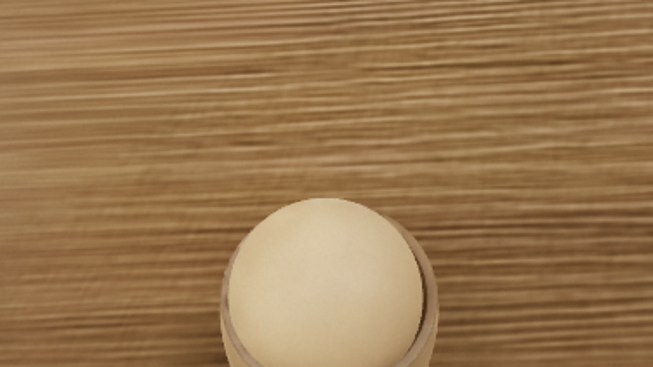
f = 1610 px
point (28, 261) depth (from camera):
41.4 cm.
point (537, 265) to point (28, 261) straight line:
13.1 cm.
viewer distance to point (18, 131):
43.3 cm.
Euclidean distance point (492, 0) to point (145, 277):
12.6 cm.
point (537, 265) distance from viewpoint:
41.3 cm.
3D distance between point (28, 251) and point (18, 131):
3.7 cm.
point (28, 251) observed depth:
41.6 cm.
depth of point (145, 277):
41.2 cm.
